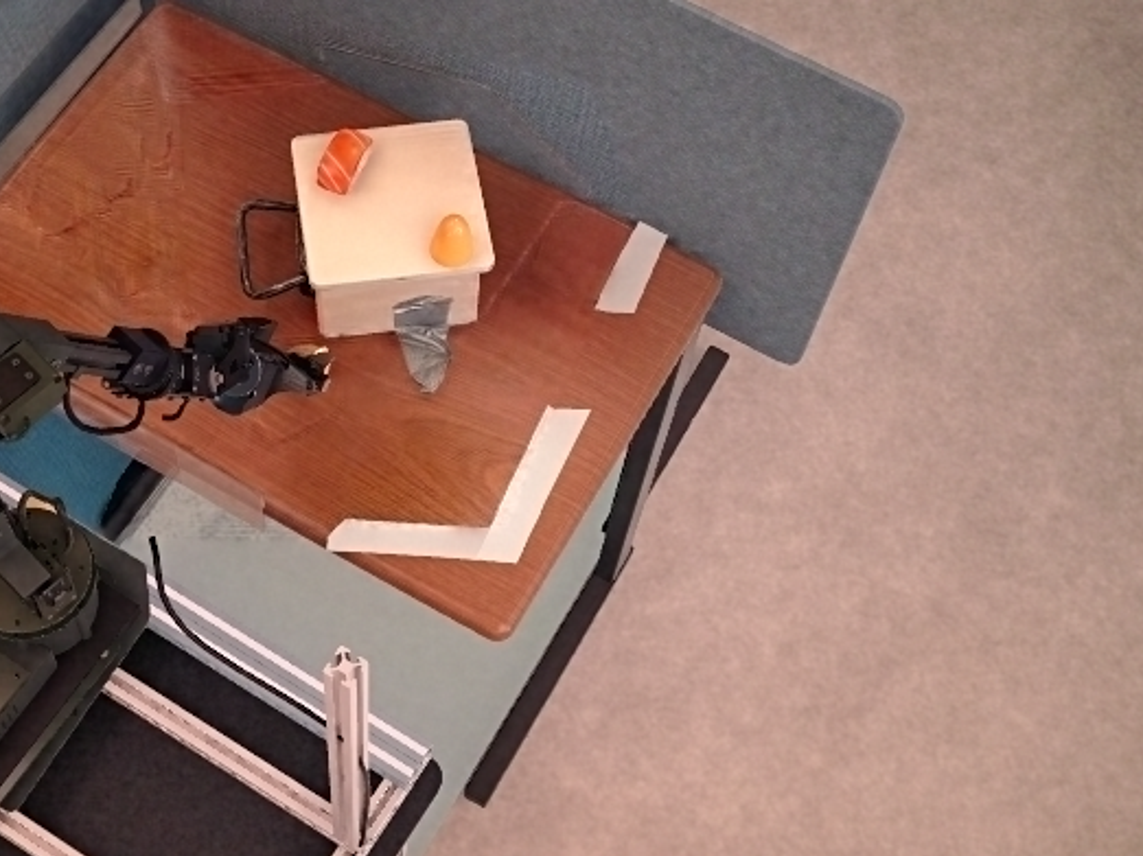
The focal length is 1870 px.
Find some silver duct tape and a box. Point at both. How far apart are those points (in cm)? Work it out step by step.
Silver duct tape: pixel (430, 342), depth ≈ 158.2 cm
Box: pixel (358, 257), depth ≈ 149.8 cm
Difference in the image plane ≈ 8.5 cm
Depth difference = 158.2 - 149.8 = 8.4 cm
Distance = sqrt(difference in the image plane^2 + depth difference^2) = sqrt(8.5^2 + 8.4^2) = 12.0 cm
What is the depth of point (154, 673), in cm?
148.0
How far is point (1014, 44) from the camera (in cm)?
258.2
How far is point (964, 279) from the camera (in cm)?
241.4
